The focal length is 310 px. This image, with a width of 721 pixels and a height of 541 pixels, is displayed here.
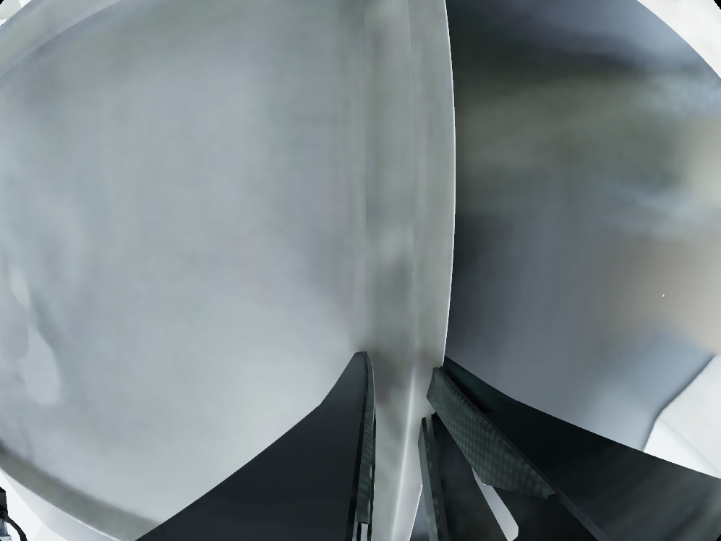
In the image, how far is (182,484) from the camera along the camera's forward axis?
0.319ft

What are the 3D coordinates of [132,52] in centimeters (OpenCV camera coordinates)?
(-7.0, -6.7, 5.9)

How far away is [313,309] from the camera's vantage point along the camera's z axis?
0.081 m

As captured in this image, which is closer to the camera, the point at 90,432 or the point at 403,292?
the point at 403,292

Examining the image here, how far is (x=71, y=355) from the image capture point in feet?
0.265

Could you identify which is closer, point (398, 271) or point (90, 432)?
point (398, 271)

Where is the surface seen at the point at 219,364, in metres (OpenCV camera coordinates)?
(-0.042, 0.028, 0.083)

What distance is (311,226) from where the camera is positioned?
0.075 metres

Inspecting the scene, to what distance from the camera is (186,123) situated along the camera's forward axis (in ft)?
0.220

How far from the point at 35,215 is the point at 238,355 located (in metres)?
0.098

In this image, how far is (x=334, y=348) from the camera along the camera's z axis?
3.29 inches

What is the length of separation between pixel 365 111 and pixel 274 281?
0.049 m

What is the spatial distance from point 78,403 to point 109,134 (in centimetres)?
11.3

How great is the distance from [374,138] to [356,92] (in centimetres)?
1.4

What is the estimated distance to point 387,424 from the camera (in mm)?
78

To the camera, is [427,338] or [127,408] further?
[127,408]

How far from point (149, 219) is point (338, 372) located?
0.070 m

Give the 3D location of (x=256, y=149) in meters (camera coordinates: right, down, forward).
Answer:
(-0.026, -0.030, 0.070)

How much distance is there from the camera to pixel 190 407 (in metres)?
0.087

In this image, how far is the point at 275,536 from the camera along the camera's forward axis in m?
0.018
